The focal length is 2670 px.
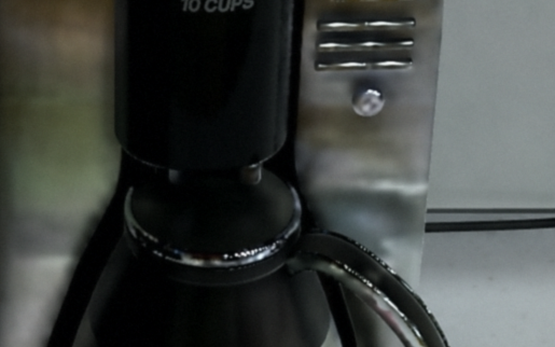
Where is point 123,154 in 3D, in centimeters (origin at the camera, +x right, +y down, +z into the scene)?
(-7.8, -1.0, 136.3)

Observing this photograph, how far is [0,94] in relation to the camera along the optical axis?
1.238 metres

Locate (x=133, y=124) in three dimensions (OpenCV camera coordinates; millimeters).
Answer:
(-66, -22, 1222)

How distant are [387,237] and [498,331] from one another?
237 millimetres

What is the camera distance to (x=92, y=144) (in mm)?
1252

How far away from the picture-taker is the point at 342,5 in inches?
48.00

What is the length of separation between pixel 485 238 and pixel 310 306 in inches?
13.44

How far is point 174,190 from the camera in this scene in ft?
4.132

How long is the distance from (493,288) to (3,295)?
1.152ft

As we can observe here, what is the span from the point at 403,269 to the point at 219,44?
189mm

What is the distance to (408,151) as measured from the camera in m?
1.268

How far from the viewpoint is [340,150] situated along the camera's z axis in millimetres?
1265

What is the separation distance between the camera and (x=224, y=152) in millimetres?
1220

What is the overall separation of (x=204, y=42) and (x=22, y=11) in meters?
0.089

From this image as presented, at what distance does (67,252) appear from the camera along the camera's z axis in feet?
4.239

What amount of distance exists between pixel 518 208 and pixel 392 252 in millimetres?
316

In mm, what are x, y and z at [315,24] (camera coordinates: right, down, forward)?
(17, -68, 1224)

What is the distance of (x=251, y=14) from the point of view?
118.0 cm
